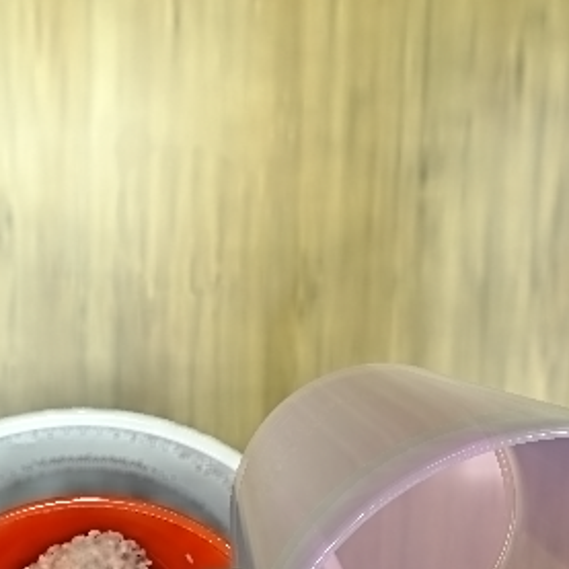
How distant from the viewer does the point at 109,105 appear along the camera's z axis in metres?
0.294

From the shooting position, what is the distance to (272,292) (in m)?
0.307

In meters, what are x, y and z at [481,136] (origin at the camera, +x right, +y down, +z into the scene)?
(0.061, -0.046, 0.313)

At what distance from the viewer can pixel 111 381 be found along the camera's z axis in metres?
0.303

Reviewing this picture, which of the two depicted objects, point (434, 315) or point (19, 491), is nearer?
point (19, 491)

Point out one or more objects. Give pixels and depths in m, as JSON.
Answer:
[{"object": "white grains", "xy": [99, 563], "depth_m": 0.293}]

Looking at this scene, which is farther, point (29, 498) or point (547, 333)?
point (547, 333)

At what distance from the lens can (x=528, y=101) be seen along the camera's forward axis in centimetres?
31.4

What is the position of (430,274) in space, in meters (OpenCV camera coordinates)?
(0.046, -0.003, 0.315)

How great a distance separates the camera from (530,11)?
1.020 ft

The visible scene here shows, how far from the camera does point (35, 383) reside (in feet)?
0.981

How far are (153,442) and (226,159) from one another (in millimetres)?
91

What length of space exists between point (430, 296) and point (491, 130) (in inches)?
2.17

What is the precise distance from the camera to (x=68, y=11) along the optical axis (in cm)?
28.9

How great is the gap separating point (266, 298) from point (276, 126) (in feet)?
0.174

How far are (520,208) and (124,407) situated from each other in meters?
0.140

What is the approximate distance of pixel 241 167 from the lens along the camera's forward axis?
302mm
